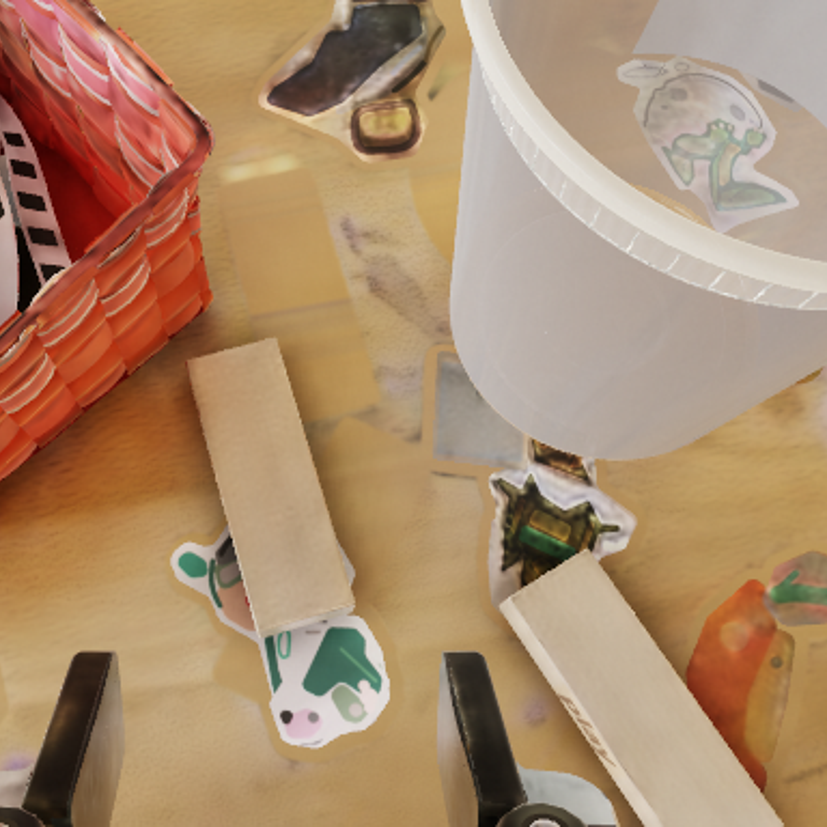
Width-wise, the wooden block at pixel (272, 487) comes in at 2.5 cm.
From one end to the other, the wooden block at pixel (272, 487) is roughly 7.5 cm.
